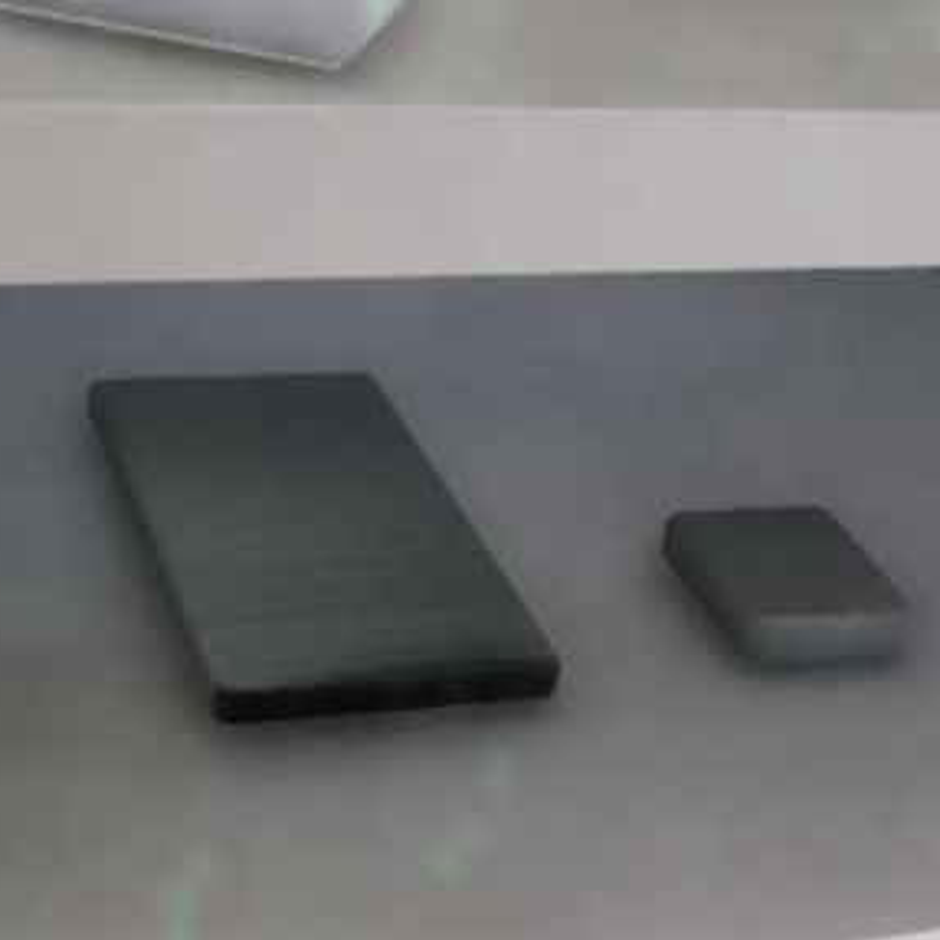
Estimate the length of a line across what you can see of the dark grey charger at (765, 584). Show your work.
True span ≈ 6.1 cm
Edge pixels: (688, 590), (890, 576)
Span in the image = sqrt((890 - 688)^2 + (590 - 576)^2) = 202 px
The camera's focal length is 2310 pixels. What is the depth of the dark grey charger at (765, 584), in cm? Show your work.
Distance from the camera = focal length * true span / span in the image = 2310 * 6.1 / 202 = 69.8 cm
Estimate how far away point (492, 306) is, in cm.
89.0
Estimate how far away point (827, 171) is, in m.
0.45
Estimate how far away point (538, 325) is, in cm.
87.9
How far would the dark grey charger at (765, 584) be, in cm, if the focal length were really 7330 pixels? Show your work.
Distance from the camera = focal length * true span / span in the image = 7330 * 6.1 / 202 = 221.4 cm
